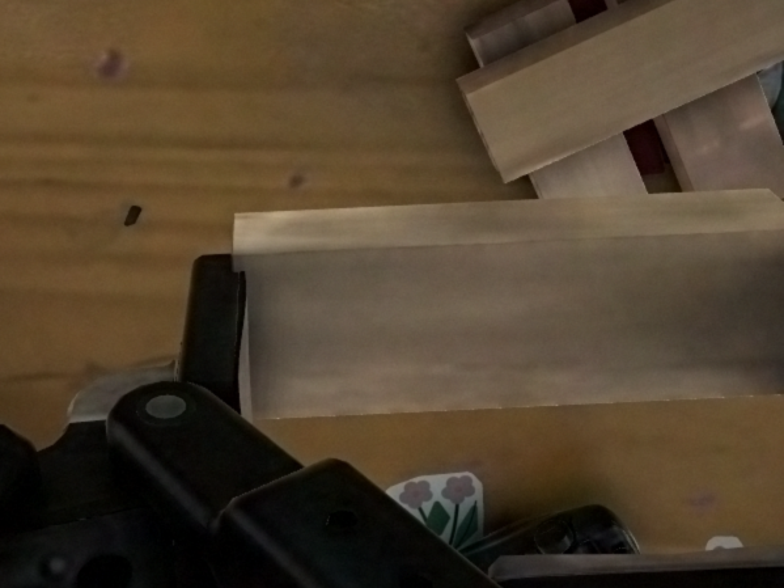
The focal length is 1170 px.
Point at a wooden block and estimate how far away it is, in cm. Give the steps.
Position in the image: (528, 288)
Opposite edges: (506, 200), (515, 407)
Size in the image = √((515 − 506)² + (407 − 200)²) = 207 px
Physical size ≈ 2.8 cm
Distance = focal length × physical size / size in the image = 1170 × 2.8 / 207 = 15.8 cm
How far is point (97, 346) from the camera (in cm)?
32.3
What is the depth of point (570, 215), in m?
0.158
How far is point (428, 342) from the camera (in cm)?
15.5
